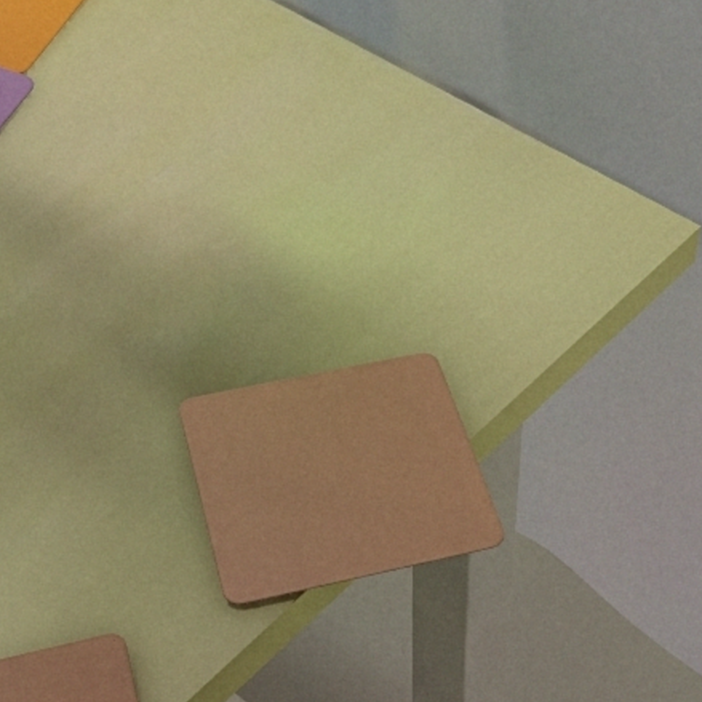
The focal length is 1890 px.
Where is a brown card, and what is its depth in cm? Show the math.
Pixel: (355, 437)
Edge pixels: (201, 504), (469, 444)
Size in pixels = √((469 - 201)² + (504 - 444)²) = 275 px
True size ≈ 9.9 cm
Depth = focal length × true size / size in pixels = 1890 × 9.9 / 275 = 68.0 cm
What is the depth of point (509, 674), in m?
1.478
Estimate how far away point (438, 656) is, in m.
0.957
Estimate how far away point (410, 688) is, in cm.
147.4
